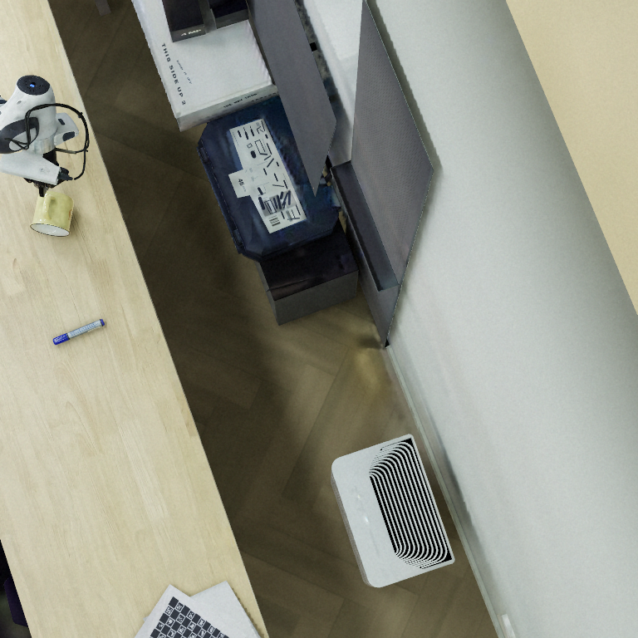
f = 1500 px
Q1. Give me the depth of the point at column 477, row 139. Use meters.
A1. 2.05

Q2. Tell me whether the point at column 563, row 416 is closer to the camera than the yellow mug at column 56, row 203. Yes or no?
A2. Yes.

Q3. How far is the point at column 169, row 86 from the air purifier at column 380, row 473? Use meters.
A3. 1.11

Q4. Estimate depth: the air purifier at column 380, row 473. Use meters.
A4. 3.73

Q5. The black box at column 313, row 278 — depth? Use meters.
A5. 3.90

